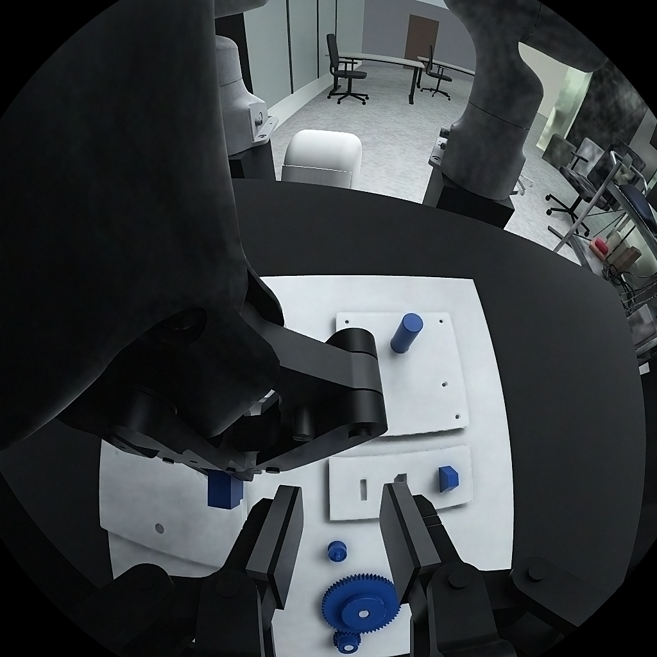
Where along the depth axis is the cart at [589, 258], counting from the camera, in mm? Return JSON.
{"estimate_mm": 842}
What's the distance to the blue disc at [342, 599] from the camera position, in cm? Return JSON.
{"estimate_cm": 13.0}
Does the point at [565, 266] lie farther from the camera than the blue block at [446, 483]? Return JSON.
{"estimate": true}
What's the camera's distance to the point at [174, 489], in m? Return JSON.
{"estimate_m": 0.163}
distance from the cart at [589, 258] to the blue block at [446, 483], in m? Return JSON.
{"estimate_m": 1.450}
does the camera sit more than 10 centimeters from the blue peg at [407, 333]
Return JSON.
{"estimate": true}
